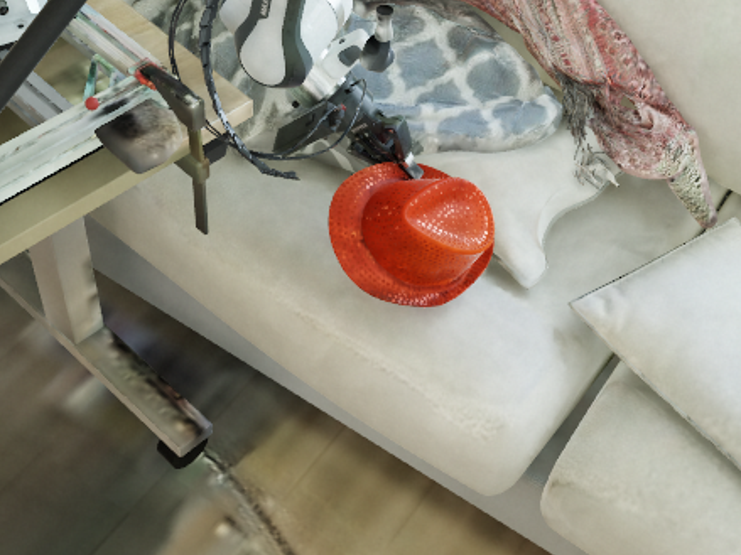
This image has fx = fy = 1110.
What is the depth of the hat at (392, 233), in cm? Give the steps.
Actual size ~ 22.9 cm
Edges: (329, 230), (494, 239)
Size in pixels = sqrt((494 - 329)**2 + (239 - 230)**2) = 165 px
Depth = focal length * actual size / size in pixels = 1110 * 22.9 / 165 = 154.1 cm
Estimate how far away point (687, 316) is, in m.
1.60
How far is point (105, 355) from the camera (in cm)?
185.3
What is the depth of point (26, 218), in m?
1.20
